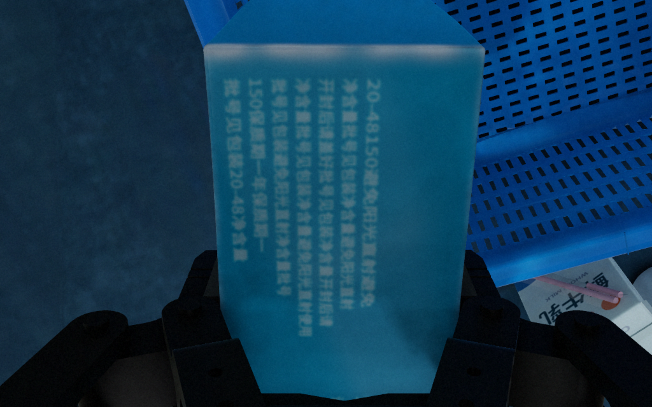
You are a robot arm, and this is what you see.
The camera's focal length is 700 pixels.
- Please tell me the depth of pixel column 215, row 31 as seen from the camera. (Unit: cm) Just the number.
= 33.3
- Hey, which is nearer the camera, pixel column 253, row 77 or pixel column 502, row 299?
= pixel column 253, row 77
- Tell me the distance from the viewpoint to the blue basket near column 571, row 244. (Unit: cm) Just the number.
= 37.8
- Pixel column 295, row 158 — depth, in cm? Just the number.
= 13.6
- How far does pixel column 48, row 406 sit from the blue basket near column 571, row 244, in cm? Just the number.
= 31.6
